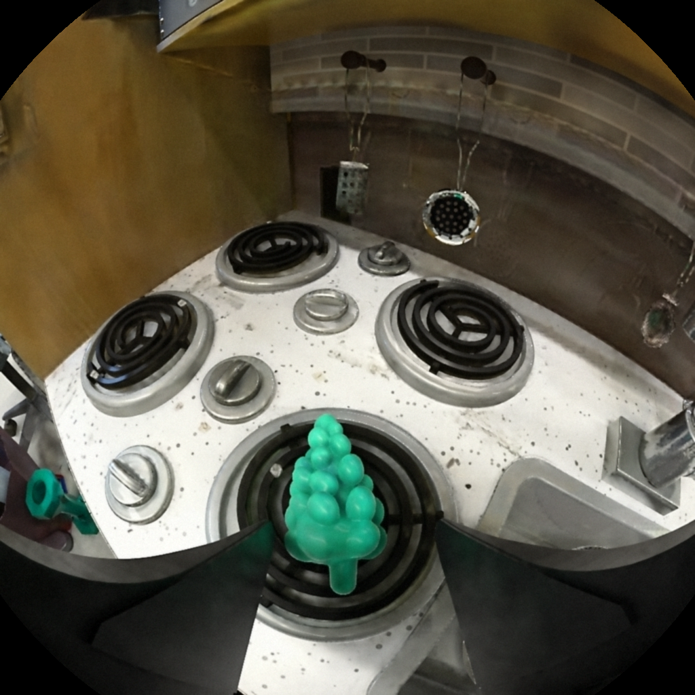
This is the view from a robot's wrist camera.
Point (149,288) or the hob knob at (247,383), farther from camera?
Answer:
Point (149,288)
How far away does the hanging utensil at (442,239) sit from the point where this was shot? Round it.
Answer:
22 centimeters
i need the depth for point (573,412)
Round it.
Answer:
18 centimeters
